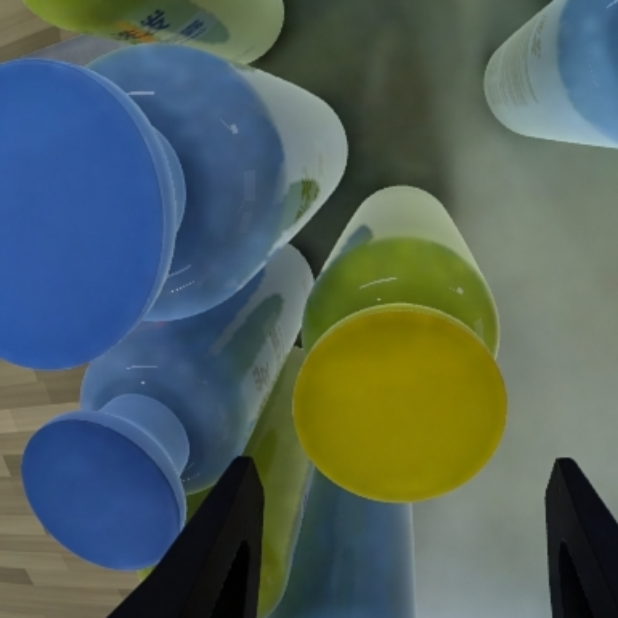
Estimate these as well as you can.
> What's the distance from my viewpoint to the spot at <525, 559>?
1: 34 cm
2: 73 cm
1
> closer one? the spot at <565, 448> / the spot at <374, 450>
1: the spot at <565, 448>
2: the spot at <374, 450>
2
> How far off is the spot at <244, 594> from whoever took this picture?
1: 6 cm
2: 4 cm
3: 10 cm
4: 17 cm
3
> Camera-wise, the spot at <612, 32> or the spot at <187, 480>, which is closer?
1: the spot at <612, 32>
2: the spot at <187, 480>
1
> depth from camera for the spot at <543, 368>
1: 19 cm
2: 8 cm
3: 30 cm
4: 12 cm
3
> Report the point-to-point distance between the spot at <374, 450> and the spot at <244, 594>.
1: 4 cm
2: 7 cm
1
